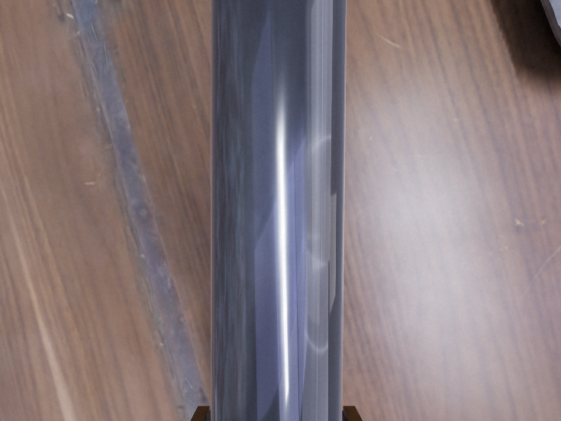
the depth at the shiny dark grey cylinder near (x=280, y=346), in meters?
0.093 m, roughly.
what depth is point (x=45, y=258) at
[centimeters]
24.1 cm, roughly.
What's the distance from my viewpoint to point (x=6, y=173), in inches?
About 9.5 in from the camera.
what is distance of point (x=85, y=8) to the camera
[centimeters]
It's 22.5 cm away.
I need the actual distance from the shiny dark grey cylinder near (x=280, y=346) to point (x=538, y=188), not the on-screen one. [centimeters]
About 18.3 cm.
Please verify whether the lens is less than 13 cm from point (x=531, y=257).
no
